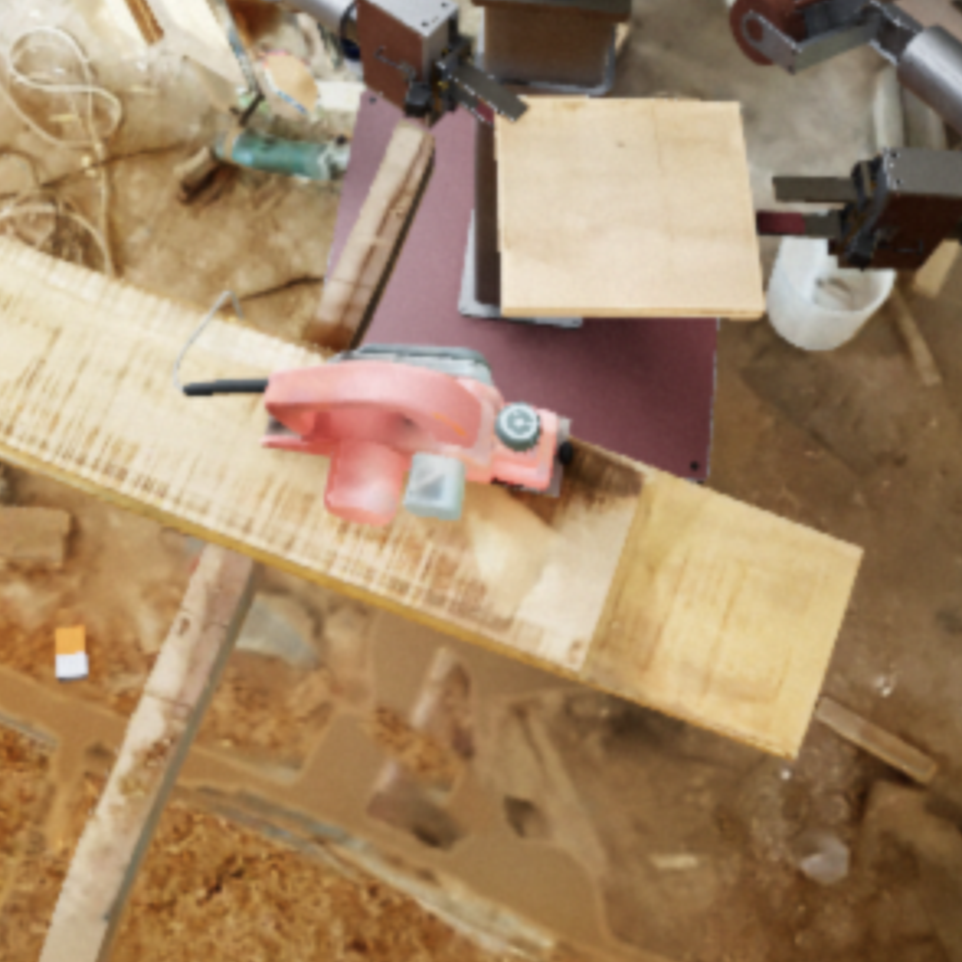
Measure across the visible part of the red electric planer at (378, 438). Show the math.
Real size: about 16.2 cm
Opposite edges: (371, 344), (386, 523)
Apparent size = sqrt((386 - 371)^2 + (523 - 344)^2) = 180 px
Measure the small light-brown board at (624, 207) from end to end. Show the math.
Real size: about 21.9 cm
Opposite edges: (498, 207), (752, 207)
Apparent size = 752 - 498 = 254 px
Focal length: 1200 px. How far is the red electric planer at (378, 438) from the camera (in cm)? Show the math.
Distance = focal length * real size / apparent size = 1200 * 16.2 / 180 = 108.0 cm
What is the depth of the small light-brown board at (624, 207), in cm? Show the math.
Distance = focal length * real size / apparent size = 1200 * 21.9 / 254 = 103.5 cm
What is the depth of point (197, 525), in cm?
109.3
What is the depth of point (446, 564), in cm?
106.2
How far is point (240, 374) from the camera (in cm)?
112.0
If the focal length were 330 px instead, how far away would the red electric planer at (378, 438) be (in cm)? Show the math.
Distance = focal length * real size / apparent size = 330 * 16.2 / 180 = 29.7 cm
